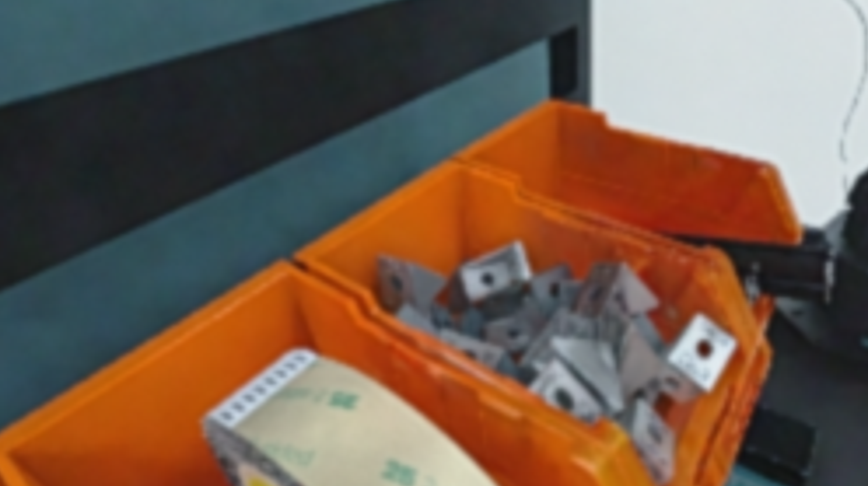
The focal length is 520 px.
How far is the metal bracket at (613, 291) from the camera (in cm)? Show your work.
True size ≈ 3.2 cm
Edges: (577, 291), (651, 291)
Size in pixels = 651 - 577 = 74 px
Distance = focal length · true size / size in pixels = 520 · 3.2 / 74 = 22.5 cm
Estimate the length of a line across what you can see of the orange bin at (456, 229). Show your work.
True size ≈ 18.1 cm
Edges: (408, 185), (720, 439)
Size in pixels = √((720 - 408)² + (439 - 185)²) = 402 px
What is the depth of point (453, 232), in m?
0.297
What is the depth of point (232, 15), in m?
0.343
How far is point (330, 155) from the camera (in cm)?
43.4
